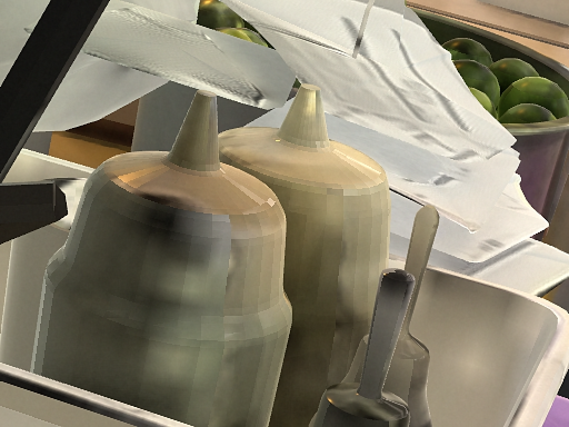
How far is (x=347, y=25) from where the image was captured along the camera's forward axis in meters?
0.729

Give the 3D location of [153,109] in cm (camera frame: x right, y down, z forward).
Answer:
(-5.4, -4.3, 86.0)

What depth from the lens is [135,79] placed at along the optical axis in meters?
0.759

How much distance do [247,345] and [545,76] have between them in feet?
1.393

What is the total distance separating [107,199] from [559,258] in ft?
0.778

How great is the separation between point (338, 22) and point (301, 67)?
0.049m

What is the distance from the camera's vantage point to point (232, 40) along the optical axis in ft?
2.338

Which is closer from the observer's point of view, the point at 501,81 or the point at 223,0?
the point at 223,0

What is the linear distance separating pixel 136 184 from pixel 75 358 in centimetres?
4.8

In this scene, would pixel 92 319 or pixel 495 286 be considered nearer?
pixel 92 319

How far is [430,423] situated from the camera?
580 millimetres

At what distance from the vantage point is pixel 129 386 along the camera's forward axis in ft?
1.750

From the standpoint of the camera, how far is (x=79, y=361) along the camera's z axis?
53.8 cm

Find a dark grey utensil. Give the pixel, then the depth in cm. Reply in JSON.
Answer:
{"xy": [382, 333], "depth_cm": 52.7}

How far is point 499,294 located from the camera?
0.647 m

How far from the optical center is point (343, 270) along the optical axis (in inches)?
23.16

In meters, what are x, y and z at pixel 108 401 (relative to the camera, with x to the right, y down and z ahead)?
(-0.044, 0.047, 0.517)
